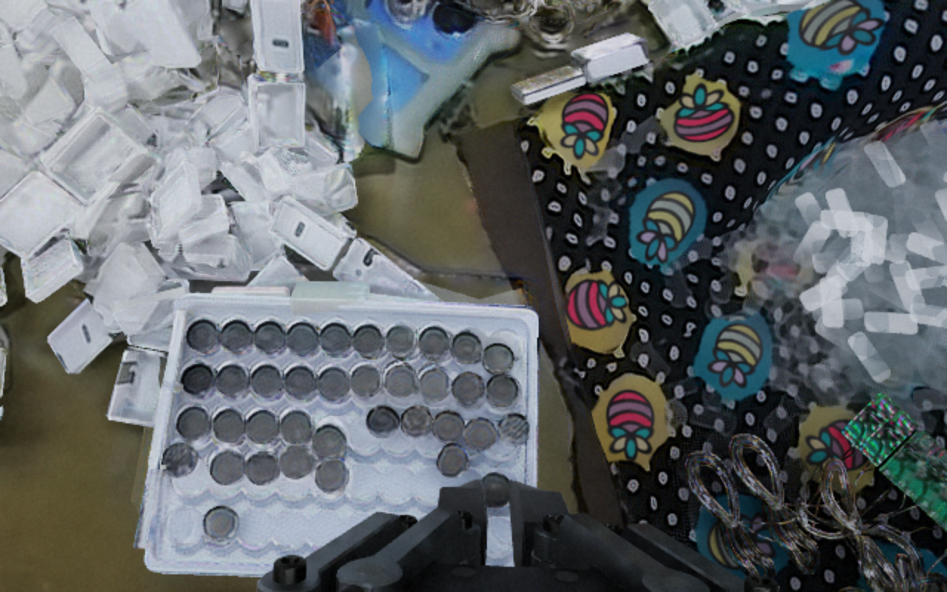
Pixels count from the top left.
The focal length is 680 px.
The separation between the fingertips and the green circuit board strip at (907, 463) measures 0.155 metres.
